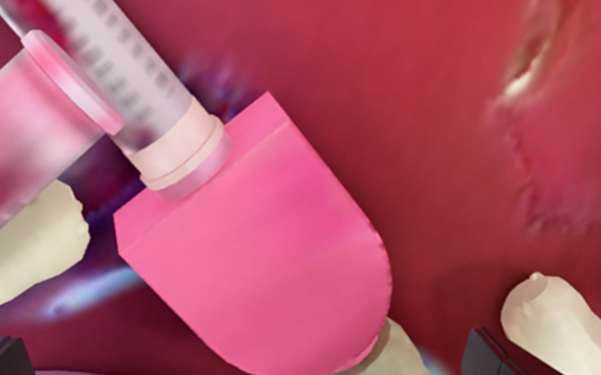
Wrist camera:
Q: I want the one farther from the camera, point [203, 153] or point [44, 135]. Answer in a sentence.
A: Point [203, 153] is farther.
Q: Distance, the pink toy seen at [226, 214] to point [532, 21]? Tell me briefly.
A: 3.8 inches
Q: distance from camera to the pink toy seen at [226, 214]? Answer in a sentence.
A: It's about 8.5 inches away.
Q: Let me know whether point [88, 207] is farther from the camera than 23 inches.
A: no
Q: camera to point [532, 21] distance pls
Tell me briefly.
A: 9.7 inches or so.
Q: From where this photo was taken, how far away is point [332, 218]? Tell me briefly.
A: Looks like 8.8 inches.
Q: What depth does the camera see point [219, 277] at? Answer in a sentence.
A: The camera is 8.7 inches from point [219, 277].
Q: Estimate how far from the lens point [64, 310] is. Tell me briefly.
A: Looks like 9.6 inches.
